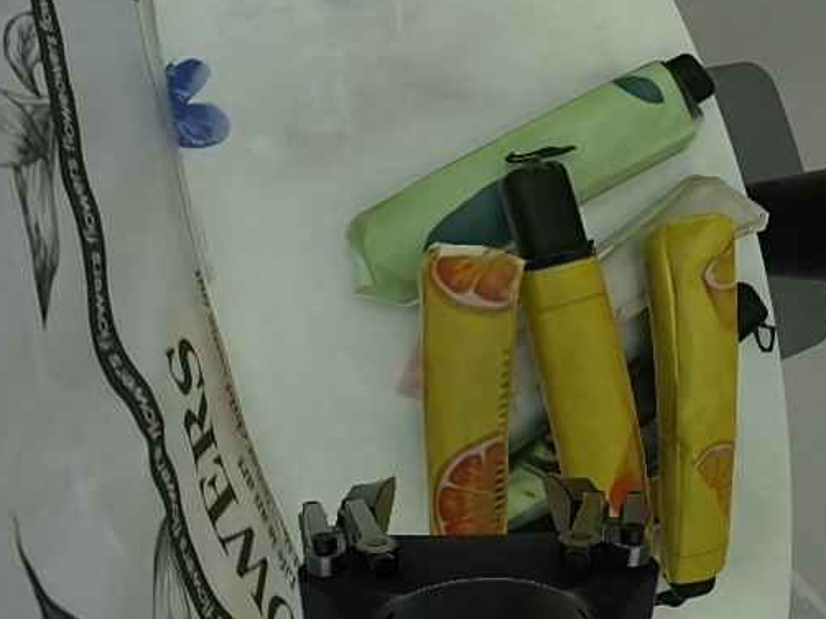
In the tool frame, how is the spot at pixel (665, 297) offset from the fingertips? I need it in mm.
Right by 103 mm / up by 88 mm / forward by 24 mm
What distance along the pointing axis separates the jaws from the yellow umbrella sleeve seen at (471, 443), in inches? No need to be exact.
1 in
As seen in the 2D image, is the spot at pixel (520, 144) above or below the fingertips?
Above
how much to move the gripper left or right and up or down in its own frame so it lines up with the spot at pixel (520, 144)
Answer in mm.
Right by 32 mm / up by 179 mm
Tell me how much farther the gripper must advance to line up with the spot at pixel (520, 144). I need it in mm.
58 mm
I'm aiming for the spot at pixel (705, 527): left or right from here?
Right
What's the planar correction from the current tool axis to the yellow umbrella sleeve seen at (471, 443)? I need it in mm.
Right by 1 mm / up by 12 mm
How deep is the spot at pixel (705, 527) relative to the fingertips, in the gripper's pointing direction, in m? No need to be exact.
0.04 m
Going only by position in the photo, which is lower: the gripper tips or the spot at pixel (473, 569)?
The spot at pixel (473, 569)
